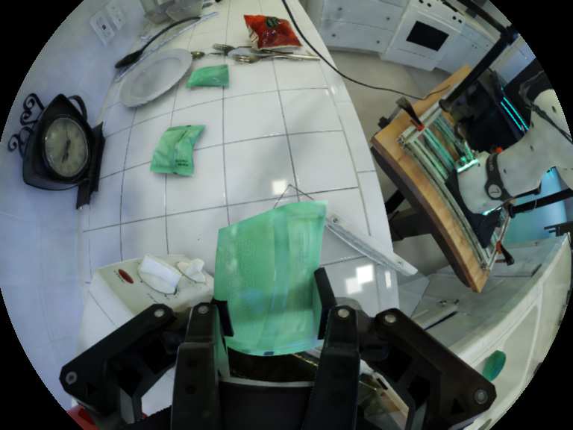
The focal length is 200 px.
Question: Shift the hand to face the black clock at pixel (71, 149): how much over and up or down in cm? Roughly is fine.
Answer: 40 cm left; 13 cm up

Question: Estimate the distance between the camera and the black clock at pixel (71, 149). Report lengths in cm. Roughly is fine.
Answer: 21 cm

